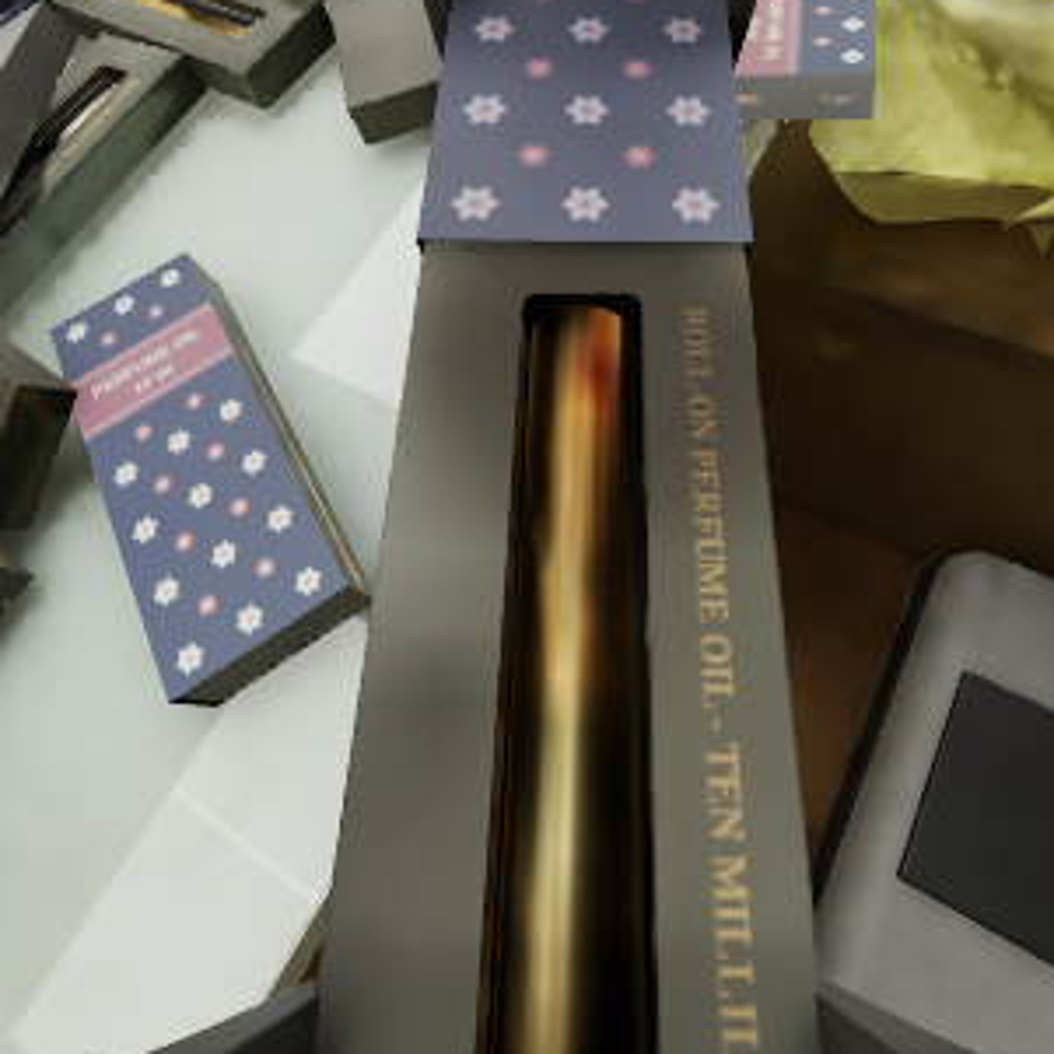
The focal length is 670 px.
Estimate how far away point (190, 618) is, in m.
0.203
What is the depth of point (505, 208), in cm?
12.1
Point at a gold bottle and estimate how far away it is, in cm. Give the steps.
Pixel: (583, 607)
Opposite edges: (508, 773), (640, 773)
Span in pixels = 640 - 508 = 132 px
True span ≈ 1.8 cm
Depth = focal length * true span / span in pixels = 670 * 1.8 / 132 = 9.1 cm
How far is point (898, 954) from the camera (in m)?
0.574
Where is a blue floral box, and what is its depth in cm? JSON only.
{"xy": [236, 565], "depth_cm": 20.7}
